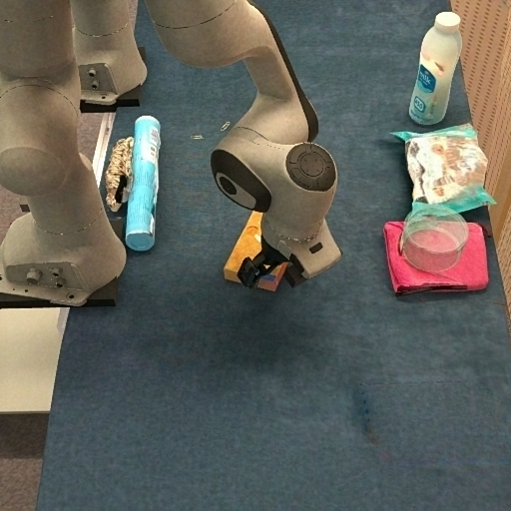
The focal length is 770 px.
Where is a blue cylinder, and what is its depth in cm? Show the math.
Pixel: (137, 209)
Opposite edges: (130, 182), (158, 184)
Apparent size = √((158 - 130)² + (184 - 182)²) = 28 px
Actual size ≈ 5.3 cm
Distance from the camera = focal length × actual size / apparent size = 770 × 5.3 / 28 = 145.8 cm
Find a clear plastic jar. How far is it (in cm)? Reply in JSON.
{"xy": [431, 263], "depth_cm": 127.9}
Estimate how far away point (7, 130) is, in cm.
98.7
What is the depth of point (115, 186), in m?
1.415
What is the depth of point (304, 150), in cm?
101.3
